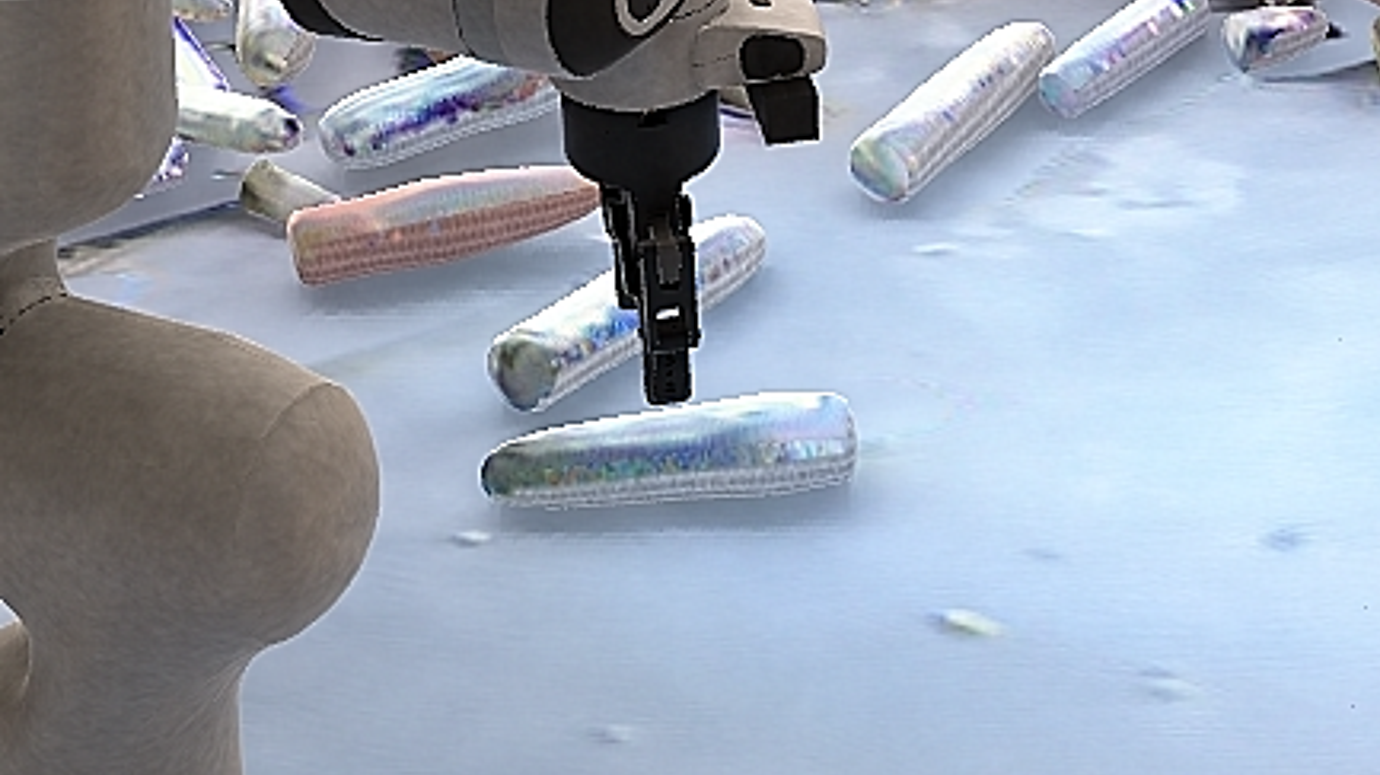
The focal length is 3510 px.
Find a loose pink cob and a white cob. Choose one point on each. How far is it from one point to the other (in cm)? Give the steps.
Loose pink cob: at (380, 247), depth: about 192.9 cm
White cob: at (422, 110), depth: about 203.2 cm
Difference across the image: about 8.1 cm
Depth difference = 203.2 - 192.9 = 10.3 cm
Total distance = sqrt(difference across the image^2 + depth difference^2) = sqrt(8.1^2 + 10.3^2) = 13.1 cm
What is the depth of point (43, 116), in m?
1.14
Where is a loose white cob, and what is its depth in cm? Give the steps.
Pixel: (811, 454)
Edges: (481, 470), (856, 436)
Apparent span = sqrt((856 - 481)^2 + (470 - 436)^2) = 377 px
True span: about 18.9 cm
Distance from the camera = focal length * true span / apparent span = 3510 * 18.9 / 377 = 176.0 cm
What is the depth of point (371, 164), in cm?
203.6
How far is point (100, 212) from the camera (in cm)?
117.5
